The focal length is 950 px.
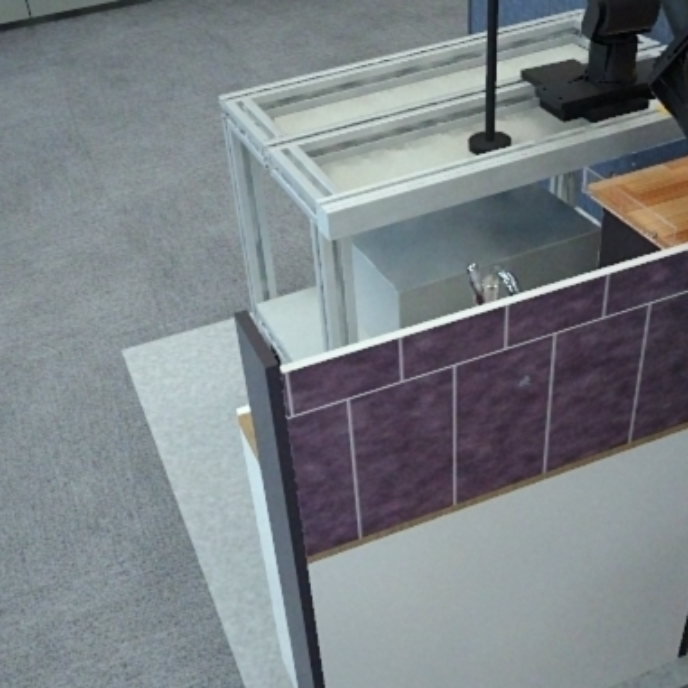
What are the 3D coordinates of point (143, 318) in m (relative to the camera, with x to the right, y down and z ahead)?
(-0.421, -0.053, 1.984)

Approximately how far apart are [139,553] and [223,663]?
254mm

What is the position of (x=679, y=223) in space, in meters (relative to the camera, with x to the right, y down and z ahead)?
(0.368, -0.133, 1.054)

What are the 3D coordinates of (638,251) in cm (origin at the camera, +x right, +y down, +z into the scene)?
(33.3, -10.4, 108.5)

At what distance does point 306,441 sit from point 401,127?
71.0 centimetres

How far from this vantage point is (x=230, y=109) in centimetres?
142.1

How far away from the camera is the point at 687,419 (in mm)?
972

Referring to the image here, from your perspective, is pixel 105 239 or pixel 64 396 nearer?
pixel 64 396

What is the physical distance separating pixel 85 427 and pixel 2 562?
31.9cm

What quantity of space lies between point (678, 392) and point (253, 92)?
0.835 m

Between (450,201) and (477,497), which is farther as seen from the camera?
(450,201)

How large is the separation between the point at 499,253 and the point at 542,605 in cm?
56.3

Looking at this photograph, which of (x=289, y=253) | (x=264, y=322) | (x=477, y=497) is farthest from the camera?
(x=289, y=253)

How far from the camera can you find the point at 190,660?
1.303 meters

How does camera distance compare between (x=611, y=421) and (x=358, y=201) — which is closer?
(x=611, y=421)

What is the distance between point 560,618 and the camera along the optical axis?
3.583 feet

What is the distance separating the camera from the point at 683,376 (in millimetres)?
931

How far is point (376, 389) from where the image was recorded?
784 mm

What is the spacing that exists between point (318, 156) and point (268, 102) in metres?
0.194

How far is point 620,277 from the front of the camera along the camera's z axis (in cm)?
82.2

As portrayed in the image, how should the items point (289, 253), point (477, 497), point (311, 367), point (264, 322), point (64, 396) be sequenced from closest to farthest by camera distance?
point (311, 367) < point (477, 497) < point (264, 322) < point (64, 396) < point (289, 253)

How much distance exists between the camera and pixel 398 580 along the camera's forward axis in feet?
3.080

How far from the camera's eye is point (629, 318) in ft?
2.807
